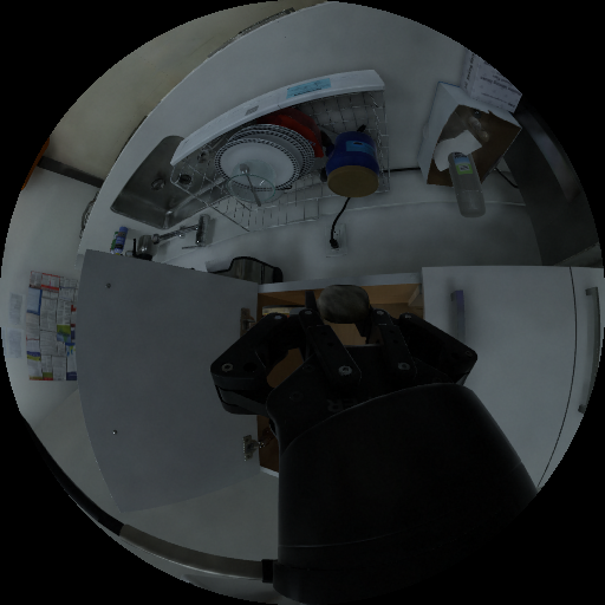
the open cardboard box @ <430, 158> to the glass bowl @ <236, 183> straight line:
58.9 cm
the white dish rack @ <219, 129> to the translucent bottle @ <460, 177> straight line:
63.2 cm
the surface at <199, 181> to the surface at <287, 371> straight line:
98.2 cm
